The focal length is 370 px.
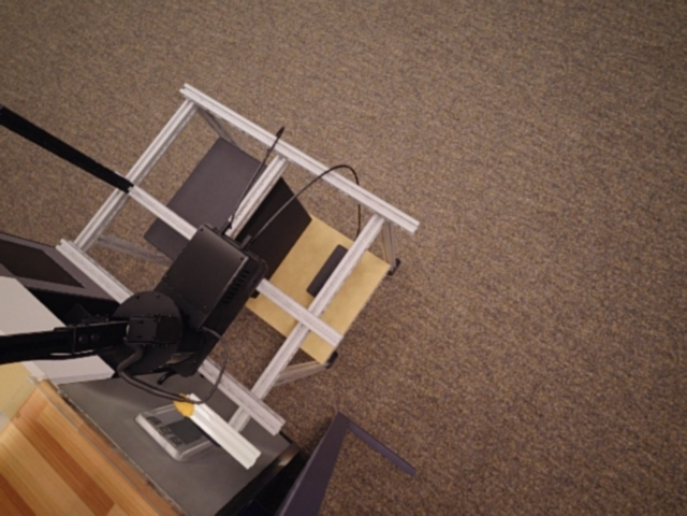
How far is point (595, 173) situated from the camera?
1035 millimetres

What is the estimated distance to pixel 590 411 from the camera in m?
0.91

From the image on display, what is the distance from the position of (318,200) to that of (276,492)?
81.4 cm

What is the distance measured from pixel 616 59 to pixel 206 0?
139.8 centimetres

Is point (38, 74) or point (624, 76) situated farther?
point (38, 74)

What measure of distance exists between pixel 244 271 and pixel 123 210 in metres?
0.97

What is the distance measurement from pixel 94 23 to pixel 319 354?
1569mm

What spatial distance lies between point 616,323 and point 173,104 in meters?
1.51

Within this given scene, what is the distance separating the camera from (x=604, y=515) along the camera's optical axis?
0.86m

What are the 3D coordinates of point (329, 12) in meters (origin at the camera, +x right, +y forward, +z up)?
(-0.050, 1.294, 0.851)

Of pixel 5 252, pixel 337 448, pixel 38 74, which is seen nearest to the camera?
pixel 337 448

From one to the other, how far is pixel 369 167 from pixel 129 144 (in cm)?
84.9

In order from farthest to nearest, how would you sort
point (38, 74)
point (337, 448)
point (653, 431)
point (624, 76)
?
point (38, 74), point (624, 76), point (653, 431), point (337, 448)

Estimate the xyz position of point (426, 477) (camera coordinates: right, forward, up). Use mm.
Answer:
(208, 933, -549)

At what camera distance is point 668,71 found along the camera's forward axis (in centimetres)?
106.7

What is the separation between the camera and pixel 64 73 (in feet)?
4.65

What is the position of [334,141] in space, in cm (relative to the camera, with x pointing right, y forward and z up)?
(-2.9, 118.0, 36.8)

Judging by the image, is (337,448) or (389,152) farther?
(389,152)

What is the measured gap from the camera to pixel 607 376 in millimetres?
922

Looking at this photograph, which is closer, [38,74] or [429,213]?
[429,213]

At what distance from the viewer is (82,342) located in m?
0.36

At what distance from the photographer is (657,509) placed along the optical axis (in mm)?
848

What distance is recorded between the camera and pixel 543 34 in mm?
1152
